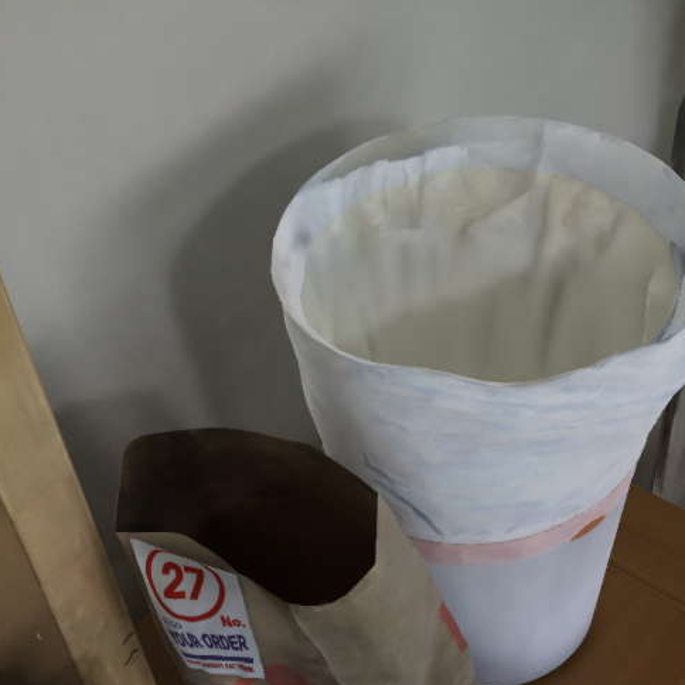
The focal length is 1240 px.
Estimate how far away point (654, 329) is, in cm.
71.0
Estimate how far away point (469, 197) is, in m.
0.79
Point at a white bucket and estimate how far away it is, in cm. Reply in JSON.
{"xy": [518, 268], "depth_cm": 81.7}
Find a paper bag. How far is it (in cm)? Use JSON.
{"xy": [280, 605], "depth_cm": 59.7}
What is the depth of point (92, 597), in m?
0.68
